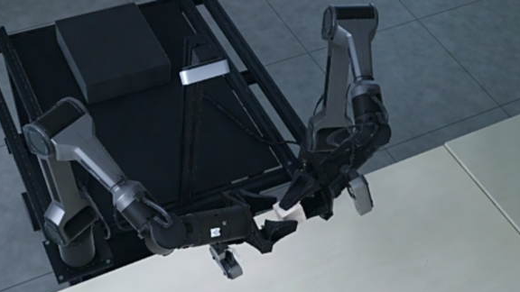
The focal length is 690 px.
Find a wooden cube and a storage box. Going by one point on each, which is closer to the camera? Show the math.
Wooden cube: pixel (284, 215), depth ≈ 121.4 cm
Storage box: pixel (129, 59), depth ≈ 179.8 cm
Compare the depths: 121.4 < 179.8
Closer to the camera: wooden cube
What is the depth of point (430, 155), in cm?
176.7
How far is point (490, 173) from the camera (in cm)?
173.6
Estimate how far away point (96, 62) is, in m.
1.781
